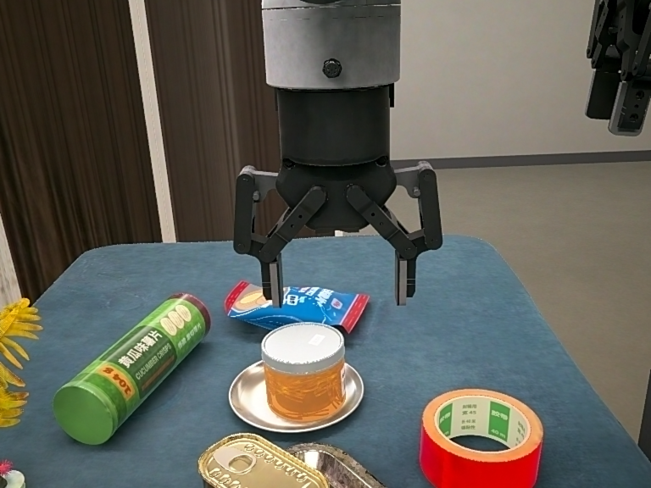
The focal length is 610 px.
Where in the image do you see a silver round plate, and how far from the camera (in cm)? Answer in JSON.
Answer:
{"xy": [246, 396], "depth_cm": 65.3}

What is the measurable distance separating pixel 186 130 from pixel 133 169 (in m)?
0.17

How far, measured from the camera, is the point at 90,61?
1.27m

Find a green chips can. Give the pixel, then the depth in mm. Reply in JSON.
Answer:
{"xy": [171, 333], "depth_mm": 683}

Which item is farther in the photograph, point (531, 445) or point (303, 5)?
point (531, 445)

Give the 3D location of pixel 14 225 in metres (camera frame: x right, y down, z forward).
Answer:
(-0.574, -0.034, 1.131)

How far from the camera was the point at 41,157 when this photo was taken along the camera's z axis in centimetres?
117.8

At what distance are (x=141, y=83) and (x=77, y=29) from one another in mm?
210

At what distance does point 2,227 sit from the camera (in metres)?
1.10

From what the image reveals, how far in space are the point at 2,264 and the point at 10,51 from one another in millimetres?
383

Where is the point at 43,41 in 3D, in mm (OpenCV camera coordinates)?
(-534, -383, 1160)

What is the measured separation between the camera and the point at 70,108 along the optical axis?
1.24 meters

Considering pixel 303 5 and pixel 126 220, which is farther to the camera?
pixel 126 220

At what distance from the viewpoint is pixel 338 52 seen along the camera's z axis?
358 millimetres

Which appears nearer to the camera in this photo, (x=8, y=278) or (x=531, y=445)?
(x=531, y=445)

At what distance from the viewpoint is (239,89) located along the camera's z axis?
60.37 inches

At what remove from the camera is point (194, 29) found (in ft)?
4.74

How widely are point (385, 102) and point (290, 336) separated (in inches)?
12.38

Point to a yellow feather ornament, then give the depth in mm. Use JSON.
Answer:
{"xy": [19, 313], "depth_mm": 524}

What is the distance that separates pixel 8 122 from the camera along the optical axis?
1.10 metres

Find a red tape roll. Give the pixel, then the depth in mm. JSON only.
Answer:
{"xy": [442, 462], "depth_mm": 508}
